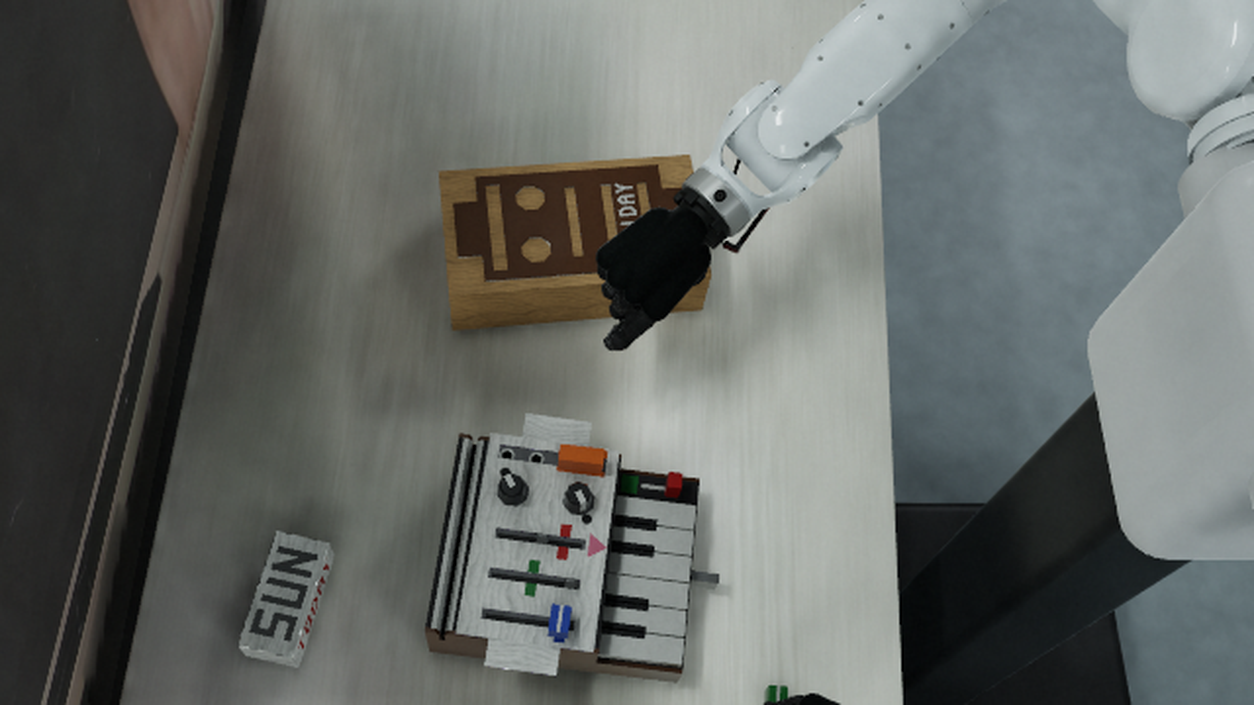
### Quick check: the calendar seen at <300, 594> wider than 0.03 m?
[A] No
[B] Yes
[B]

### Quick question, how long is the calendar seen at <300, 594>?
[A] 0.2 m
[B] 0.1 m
[B]

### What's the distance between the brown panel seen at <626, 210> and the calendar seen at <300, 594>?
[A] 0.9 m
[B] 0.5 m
[B]

